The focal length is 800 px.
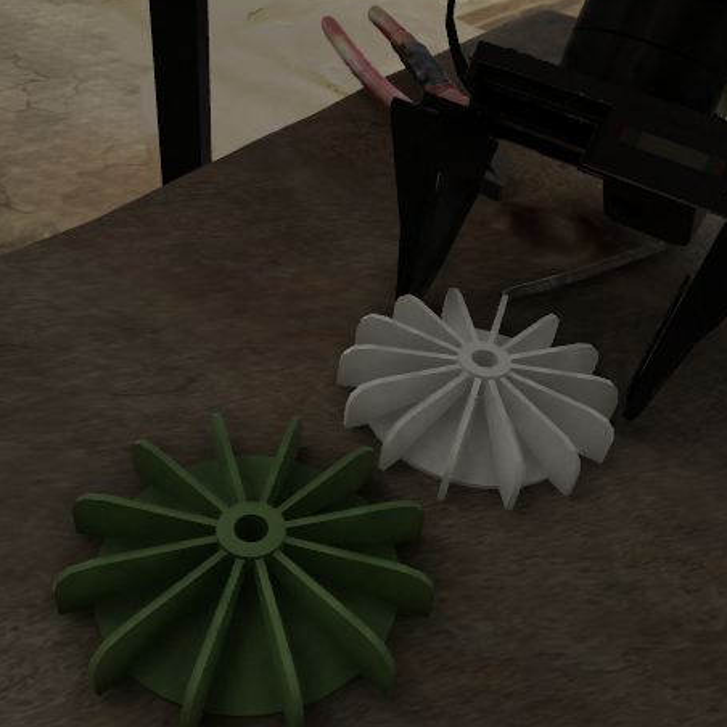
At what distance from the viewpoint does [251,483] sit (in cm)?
25.8

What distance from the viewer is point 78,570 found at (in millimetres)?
212

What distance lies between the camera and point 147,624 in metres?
0.20

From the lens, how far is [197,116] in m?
0.78

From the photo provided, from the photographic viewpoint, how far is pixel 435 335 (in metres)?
0.32

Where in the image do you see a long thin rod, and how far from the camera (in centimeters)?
(526, 288), 36.3 centimeters

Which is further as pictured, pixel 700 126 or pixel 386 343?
pixel 386 343

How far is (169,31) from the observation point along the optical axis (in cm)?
73.2

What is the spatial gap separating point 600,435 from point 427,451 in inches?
2.45

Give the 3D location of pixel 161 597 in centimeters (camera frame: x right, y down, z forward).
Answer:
(-5.4, 6.2, 20.7)

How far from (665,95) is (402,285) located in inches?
4.55

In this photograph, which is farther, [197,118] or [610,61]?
[197,118]

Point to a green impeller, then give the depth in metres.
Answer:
[203, 549], 0.223 metres

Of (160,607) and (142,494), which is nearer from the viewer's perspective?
(160,607)

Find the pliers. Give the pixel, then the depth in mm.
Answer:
(428, 71), 500 mm

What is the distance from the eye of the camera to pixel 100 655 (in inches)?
7.73

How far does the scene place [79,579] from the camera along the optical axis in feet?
0.70

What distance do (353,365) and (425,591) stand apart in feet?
0.33

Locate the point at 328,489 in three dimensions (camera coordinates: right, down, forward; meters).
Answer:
(-0.011, 0.040, 0.251)

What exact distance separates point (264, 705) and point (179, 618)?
0.111 feet

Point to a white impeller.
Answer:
[481,427]
